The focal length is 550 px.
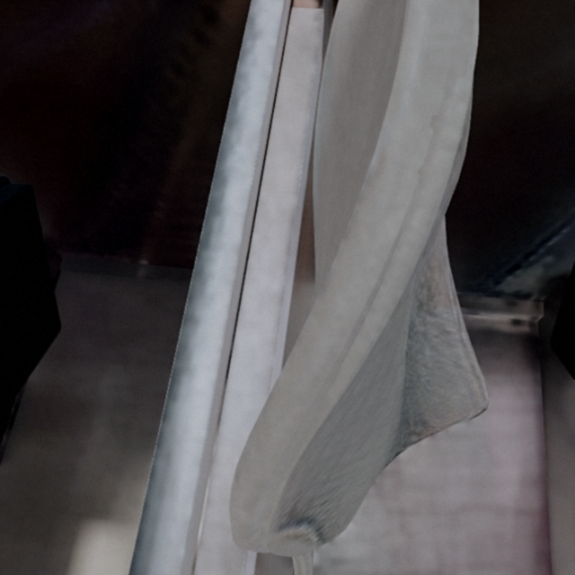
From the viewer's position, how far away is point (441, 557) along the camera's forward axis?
50.2cm

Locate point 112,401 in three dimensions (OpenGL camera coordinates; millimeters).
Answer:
(-180, -117, -564)

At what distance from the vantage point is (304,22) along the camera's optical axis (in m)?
0.212

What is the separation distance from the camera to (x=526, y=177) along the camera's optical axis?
0.390m

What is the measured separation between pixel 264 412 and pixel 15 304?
0.108ft

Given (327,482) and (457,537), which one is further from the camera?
(457,537)

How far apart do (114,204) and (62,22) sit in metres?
0.204

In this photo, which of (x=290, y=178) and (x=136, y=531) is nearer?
(x=290, y=178)

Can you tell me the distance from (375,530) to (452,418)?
387mm

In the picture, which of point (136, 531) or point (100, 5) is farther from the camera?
point (136, 531)

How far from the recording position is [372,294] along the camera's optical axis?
58mm

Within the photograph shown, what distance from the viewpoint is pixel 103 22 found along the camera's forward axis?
0.311 m

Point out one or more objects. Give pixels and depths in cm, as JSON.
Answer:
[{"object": "light grey slipper", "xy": [371, 321], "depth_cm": 5.9}]

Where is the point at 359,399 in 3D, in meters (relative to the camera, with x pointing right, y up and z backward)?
(0.012, -0.018, -0.090)

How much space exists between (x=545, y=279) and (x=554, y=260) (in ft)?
0.138

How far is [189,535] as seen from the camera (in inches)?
5.56

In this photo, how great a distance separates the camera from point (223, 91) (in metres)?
0.349

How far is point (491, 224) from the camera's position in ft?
1.483
